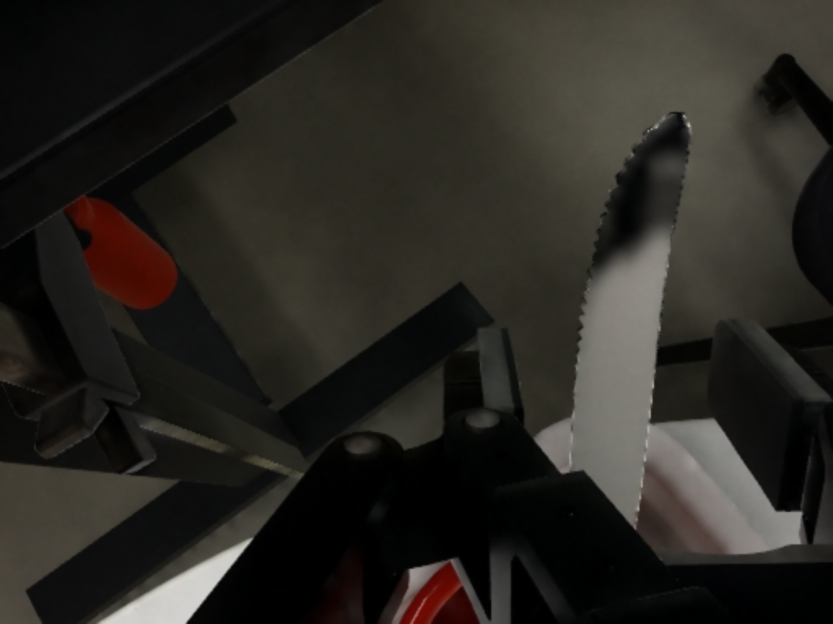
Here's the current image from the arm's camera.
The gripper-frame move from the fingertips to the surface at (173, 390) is 12.4 cm to the left, 5.3 cm down and 8.5 cm forward.
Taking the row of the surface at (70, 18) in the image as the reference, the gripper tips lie below it.
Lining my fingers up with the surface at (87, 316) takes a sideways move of 12.8 cm to the left.
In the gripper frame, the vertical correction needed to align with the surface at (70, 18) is 6.8 cm up.
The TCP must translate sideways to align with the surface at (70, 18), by 10.8 cm to the left.
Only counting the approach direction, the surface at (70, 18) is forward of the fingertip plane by 1.3 cm.
